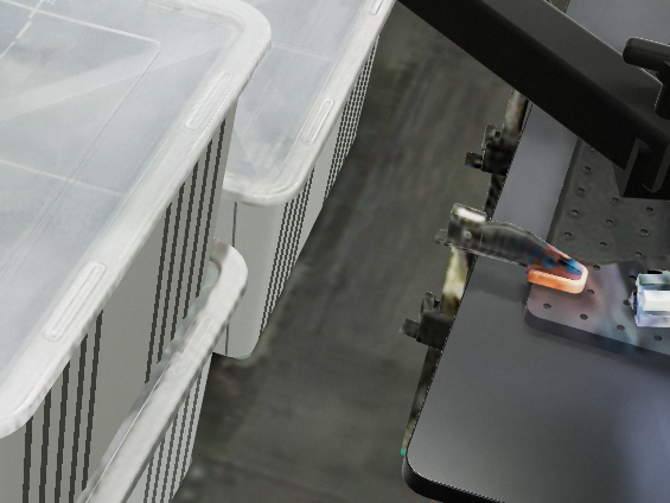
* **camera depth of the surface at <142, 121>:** 4.8 ft.
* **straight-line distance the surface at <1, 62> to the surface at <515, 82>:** 3.3 ft.
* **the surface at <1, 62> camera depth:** 4.9 ft.
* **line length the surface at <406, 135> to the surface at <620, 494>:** 4.7 ft.
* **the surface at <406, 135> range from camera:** 8.0 ft.
